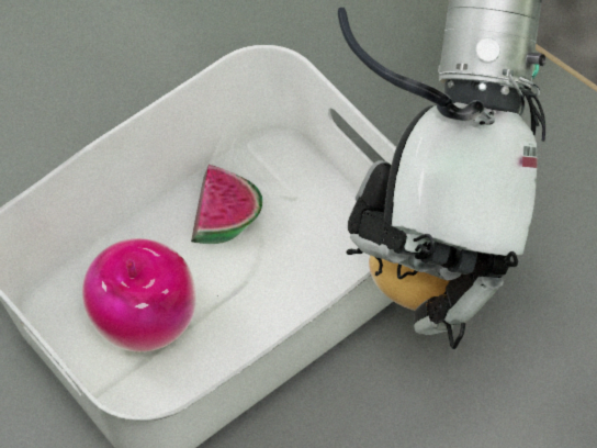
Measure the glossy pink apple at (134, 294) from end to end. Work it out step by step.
Real span ≈ 7.9 cm
Endpoints: (82, 294), (196, 294)
Span in the image = 196 - 82 = 114 px
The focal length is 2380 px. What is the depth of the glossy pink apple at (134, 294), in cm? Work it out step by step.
Distance from the camera = focal length * real span / span in the image = 2380 * 7.9 / 114 = 164.9 cm
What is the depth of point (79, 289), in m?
1.731
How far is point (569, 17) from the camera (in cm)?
282.1
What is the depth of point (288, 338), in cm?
159.9
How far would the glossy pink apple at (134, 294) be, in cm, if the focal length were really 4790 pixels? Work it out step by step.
Distance from the camera = focal length * real span / span in the image = 4790 * 7.9 / 114 = 331.9 cm
